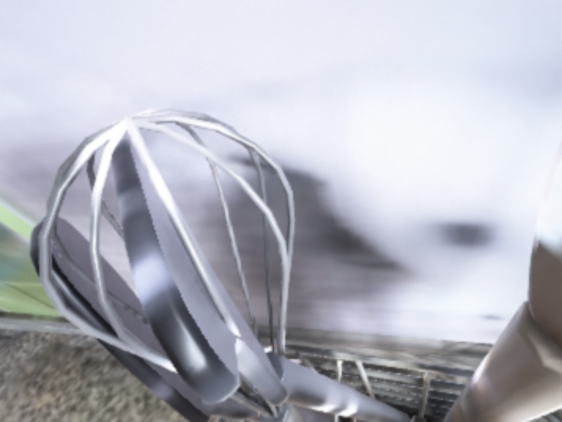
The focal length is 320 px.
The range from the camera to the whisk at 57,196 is 5.6 centimetres.
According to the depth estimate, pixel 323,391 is 10.9 centimetres from the camera.
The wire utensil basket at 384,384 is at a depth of 19.2 centimetres.
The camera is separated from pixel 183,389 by 12.2 centimetres.
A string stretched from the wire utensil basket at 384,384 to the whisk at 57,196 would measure 19.6 centimetres.
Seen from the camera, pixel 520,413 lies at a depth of 7.0 centimetres.
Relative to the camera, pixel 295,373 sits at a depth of 9.2 centimetres.
